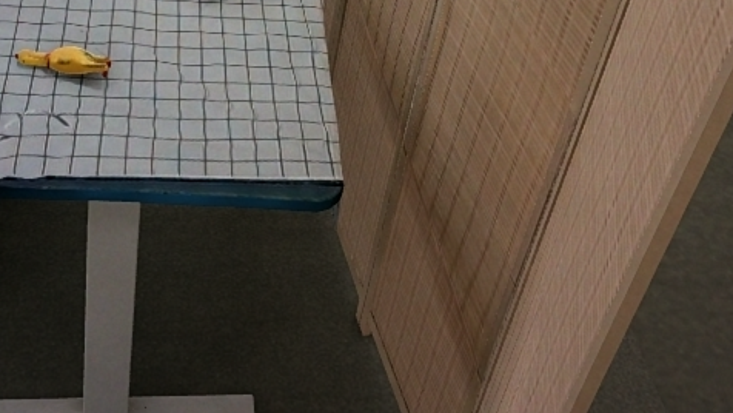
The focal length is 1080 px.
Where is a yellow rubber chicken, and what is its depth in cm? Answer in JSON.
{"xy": [70, 56], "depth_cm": 166.6}
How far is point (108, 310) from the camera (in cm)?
183.7
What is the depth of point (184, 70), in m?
1.744
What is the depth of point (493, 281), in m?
1.737
